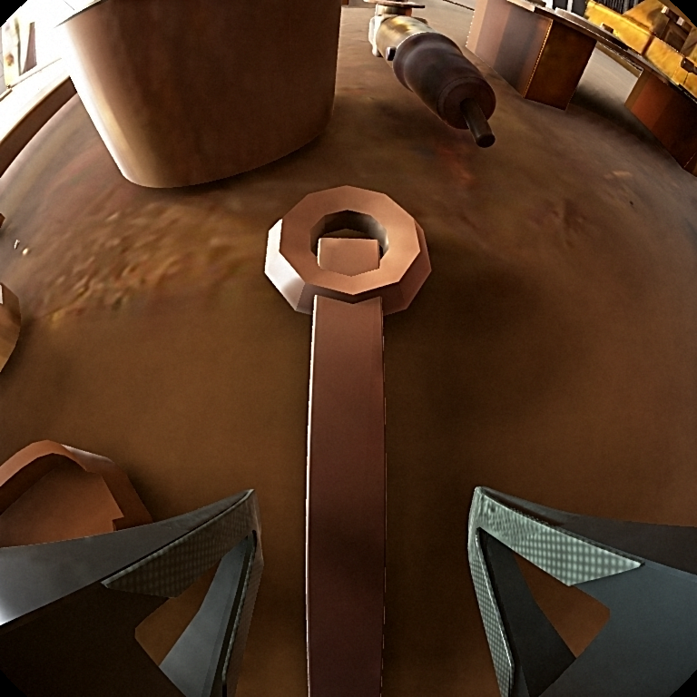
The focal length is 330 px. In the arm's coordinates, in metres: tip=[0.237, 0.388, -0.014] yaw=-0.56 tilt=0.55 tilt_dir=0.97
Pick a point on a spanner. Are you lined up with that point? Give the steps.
Spanner: at (337, 388)
Where the gripper would land: (361, 509)
Error right in the image ~ -0.008 m
Error up in the image ~ 0.039 m
Image right, in the arm's axes = (cos(yaw), sin(yaw)) = (cos(-0.56), sin(-0.56)) = (0.847, -0.531)
Image up, in the arm's axes = (-sin(yaw), cos(yaw)) = (0.531, 0.847)
Move = error right * image right + error up * image up = -0.008 * (0.847, -0.531) + 0.039 * (0.531, 0.847) = (0.014, 0.037) m
Target = tip + move = (0.237, 0.388) + (0.014, 0.037) = (0.251, 0.425) m
Distance to move = sqrt(0.014**2 + 0.037**2) = 0.040 m
Lined up (within 0.02 m)? 0.040 >= 0.02, so no
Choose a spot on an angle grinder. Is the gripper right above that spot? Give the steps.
Angle grinder: at (419, 65)
Where the gripper would land: (361, 509)
Error right in the image ~ 0.046 m
Error up in the image ~ 0.259 m
Image right, in the arm's axes = (cos(yaw), sin(yaw)) = (cos(-0.56), sin(-0.56)) = (0.847, -0.531)
Image up, in the arm's axes = (-sin(yaw), cos(yaw)) = (0.531, 0.847)
Move = error right * image right + error up * image up = 0.046 * (0.847, -0.531) + 0.259 * (0.531, 0.847) = (0.176, 0.195) m
Target = tip + move = (0.237, 0.388) + (0.176, 0.195) = (0.413, 0.583) m
Distance to move = sqrt(0.176**2 + 0.195**2) = 0.263 m
Lined up (within 0.02 m)? 0.263 >= 0.02, so no
